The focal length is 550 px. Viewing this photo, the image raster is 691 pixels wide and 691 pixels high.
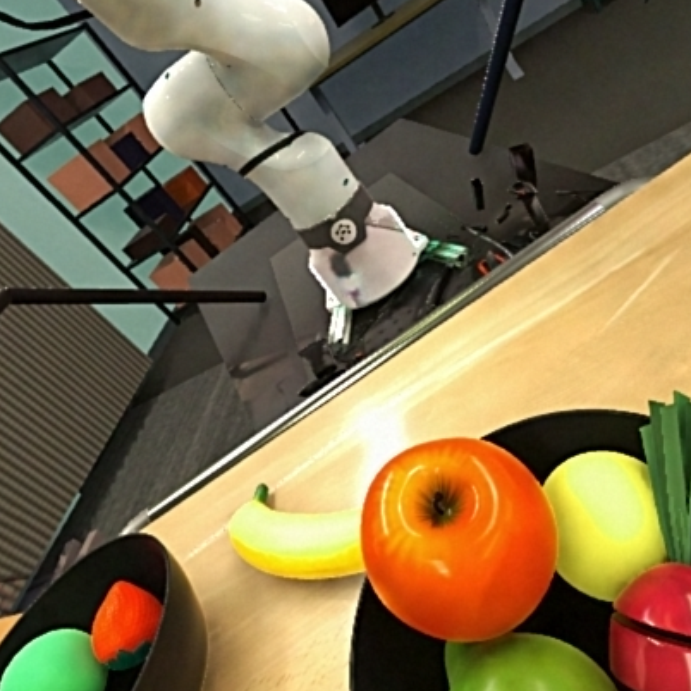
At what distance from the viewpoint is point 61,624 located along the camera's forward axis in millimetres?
418

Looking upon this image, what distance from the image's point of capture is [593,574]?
20.7cm

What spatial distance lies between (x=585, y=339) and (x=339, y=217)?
0.440m

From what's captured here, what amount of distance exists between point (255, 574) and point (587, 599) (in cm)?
22.9

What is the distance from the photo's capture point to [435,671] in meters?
0.250

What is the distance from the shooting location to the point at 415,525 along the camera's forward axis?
199 millimetres

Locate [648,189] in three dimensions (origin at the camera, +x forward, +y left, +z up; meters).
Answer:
(0.431, -0.252, 0.129)

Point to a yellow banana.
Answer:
(330, 554)

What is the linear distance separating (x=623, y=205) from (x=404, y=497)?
357 millimetres

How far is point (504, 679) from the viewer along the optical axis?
18.5 cm

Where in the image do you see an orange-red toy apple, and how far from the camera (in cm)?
(446,580), 18.7 cm

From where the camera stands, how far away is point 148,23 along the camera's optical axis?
552 mm

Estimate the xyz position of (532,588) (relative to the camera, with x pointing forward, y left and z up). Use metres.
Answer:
(0.193, -0.067, -0.084)

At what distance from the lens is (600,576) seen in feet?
0.676

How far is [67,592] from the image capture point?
0.418 m

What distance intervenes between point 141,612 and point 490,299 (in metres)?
0.340
